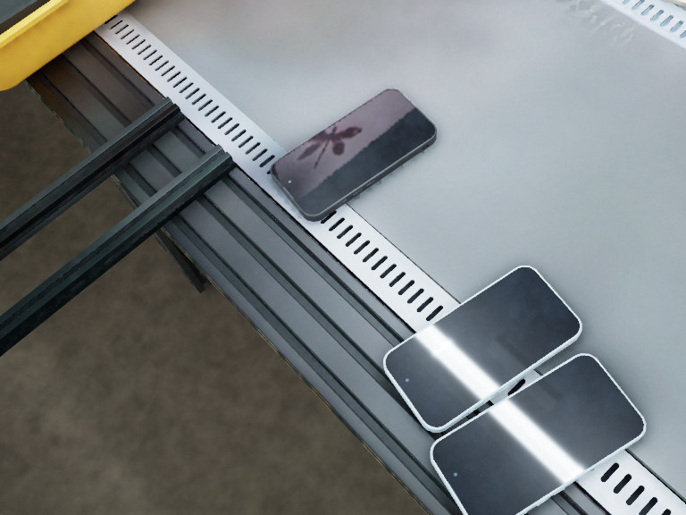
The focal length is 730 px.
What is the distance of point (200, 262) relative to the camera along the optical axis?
65.5cm

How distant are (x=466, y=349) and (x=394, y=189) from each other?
168 millimetres

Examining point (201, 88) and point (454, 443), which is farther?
point (201, 88)

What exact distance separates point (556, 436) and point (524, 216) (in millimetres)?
192

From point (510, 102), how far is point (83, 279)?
424 mm

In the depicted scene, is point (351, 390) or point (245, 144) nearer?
point (351, 390)

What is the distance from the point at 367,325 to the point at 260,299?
10.0 cm

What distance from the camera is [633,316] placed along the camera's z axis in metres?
0.58

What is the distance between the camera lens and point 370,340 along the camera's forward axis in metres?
0.60

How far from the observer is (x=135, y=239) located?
2.188 ft

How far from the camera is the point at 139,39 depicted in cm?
79.0

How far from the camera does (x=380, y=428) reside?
57.7 cm

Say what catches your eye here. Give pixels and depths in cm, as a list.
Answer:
- mobile phone (500, 343): 57.5 cm

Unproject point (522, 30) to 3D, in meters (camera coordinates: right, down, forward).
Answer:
(0.178, -0.224, 0.728)

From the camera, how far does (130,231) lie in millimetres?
655

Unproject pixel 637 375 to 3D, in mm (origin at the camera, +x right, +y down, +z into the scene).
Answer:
(225, 90, 560)

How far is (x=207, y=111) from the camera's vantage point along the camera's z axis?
733 millimetres

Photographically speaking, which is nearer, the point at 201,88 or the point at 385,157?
the point at 385,157
